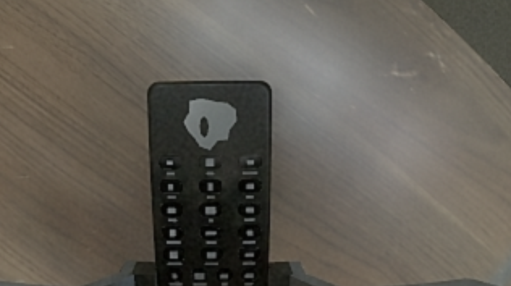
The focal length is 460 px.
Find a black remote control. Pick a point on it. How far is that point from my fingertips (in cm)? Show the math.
Where the fingertips would meet: at (213, 276), depth ≈ 19.1 cm
Black remote control: at (206, 133), depth ≈ 16.7 cm
Forward = object depth - fingertip depth = 16.7 - 19.1 = -2.4 cm
Right of the fingertips ≈ -0.2 cm
Down from the fingertips ≈ -6.2 cm
Total distance = √(forward² + right² + down²) = √((-2.4)² + (-0.2)² + (-6.2)²) = 6.7 cm
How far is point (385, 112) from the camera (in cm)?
31.6
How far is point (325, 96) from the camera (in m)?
0.315
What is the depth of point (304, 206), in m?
0.325
